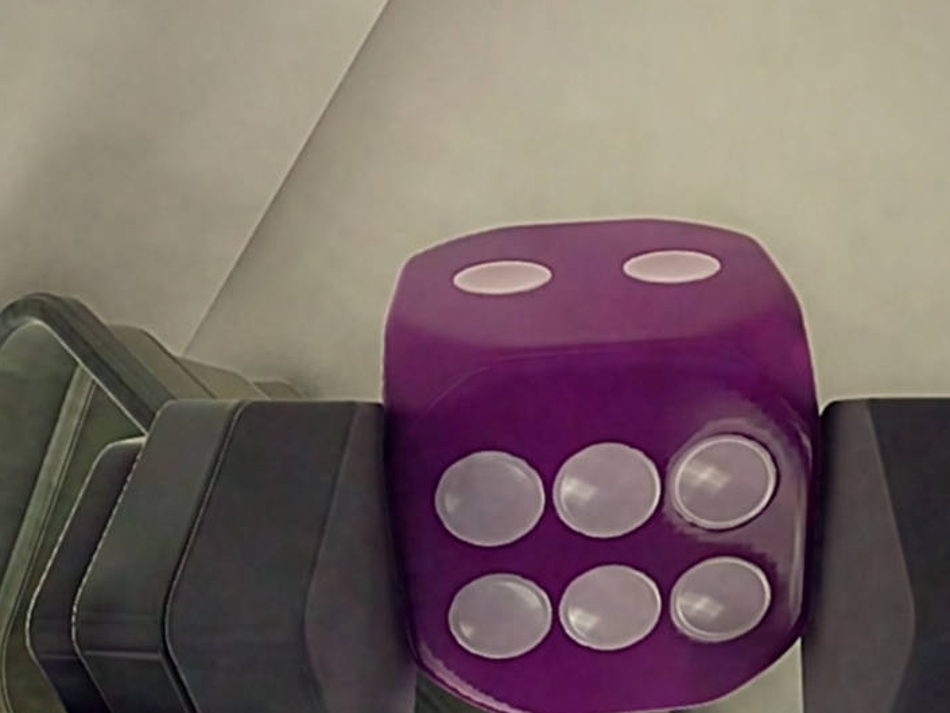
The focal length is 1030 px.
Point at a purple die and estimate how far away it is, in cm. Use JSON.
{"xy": [594, 549], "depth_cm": 8.6}
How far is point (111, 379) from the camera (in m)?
0.175
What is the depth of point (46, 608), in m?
0.065
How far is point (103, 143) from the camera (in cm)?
21.4
